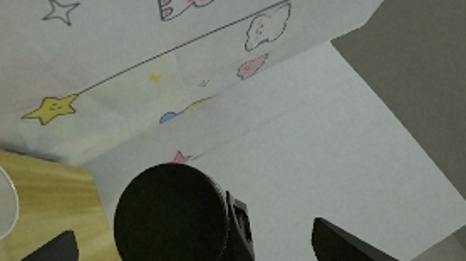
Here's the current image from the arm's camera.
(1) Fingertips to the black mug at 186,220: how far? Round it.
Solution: Looks like 7 centimetres.
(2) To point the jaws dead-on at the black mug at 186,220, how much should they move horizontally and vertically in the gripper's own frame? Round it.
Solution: It's 1 centimetre left and 4 centimetres down in the gripper's frame.
